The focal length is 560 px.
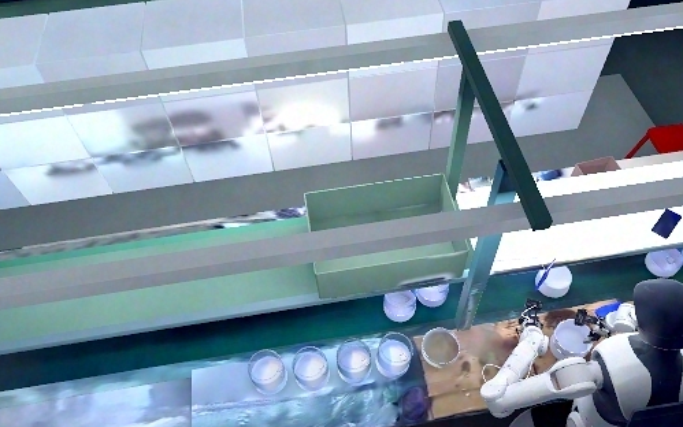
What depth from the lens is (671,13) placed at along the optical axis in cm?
208.1

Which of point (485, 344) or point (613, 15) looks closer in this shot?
point (613, 15)

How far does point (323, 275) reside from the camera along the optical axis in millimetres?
2108

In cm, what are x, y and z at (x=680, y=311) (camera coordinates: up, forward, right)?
(-29.4, 164.8, 102.1)

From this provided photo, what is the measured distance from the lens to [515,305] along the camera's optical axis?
2663mm

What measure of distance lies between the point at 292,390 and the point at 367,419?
1.166ft

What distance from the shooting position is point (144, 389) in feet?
8.239

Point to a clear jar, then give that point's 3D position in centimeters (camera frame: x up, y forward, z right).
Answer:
(356,359), at (-66.2, 251.8, 6.8)

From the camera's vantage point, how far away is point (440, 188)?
2.430 metres

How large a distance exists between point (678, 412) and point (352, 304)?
140.9cm

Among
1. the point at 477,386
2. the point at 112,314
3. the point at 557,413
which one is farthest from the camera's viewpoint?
the point at 557,413

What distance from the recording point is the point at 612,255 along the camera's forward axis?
7.589 feet

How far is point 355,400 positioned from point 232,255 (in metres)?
1.204

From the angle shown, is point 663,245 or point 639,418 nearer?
point 639,418

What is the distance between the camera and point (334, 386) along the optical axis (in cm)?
247.4

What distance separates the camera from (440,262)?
215.4 centimetres

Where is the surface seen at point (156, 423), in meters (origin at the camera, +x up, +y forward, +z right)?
(-0.913, 2.425, -0.802)

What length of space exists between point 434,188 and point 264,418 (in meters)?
1.244
